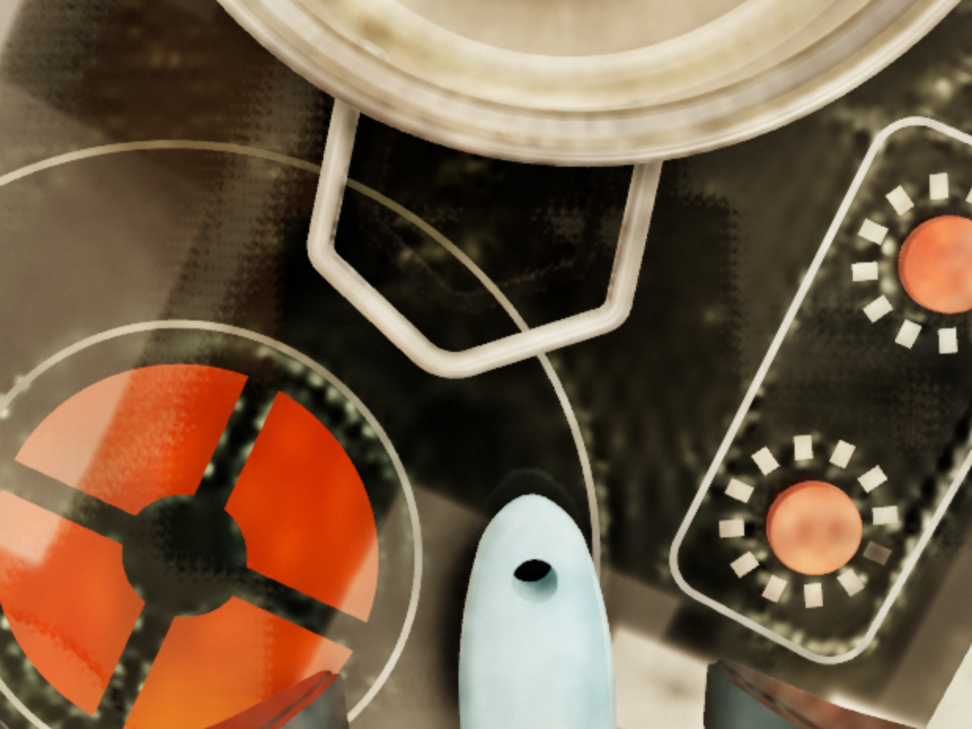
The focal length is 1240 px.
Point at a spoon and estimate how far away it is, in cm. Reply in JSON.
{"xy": [511, 635], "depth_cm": 15.0}
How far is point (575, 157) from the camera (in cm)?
12.4
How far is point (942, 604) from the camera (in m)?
0.159
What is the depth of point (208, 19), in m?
0.153
